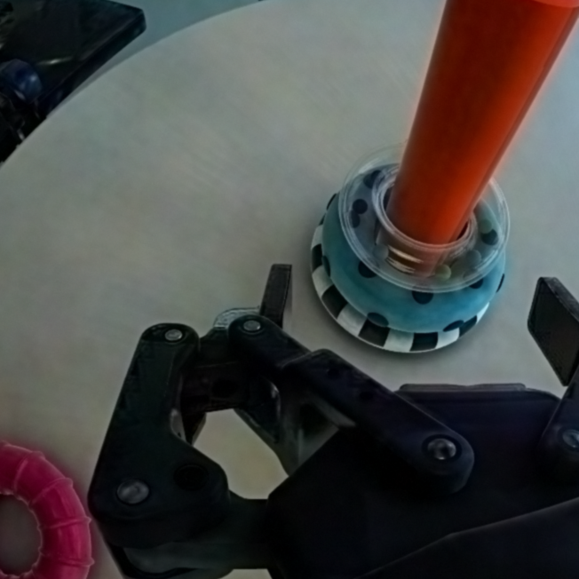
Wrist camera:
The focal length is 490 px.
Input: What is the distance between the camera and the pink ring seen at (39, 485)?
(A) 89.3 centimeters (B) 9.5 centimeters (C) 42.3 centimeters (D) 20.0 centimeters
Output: D
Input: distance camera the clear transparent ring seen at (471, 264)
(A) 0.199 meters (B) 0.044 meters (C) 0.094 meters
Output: A
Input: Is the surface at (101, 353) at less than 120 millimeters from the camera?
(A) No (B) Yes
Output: A
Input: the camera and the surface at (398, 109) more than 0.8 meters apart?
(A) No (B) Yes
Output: A
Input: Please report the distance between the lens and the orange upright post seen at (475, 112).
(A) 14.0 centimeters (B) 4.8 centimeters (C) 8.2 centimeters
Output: A
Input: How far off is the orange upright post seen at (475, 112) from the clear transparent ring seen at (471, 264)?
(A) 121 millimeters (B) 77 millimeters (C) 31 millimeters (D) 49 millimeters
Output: B
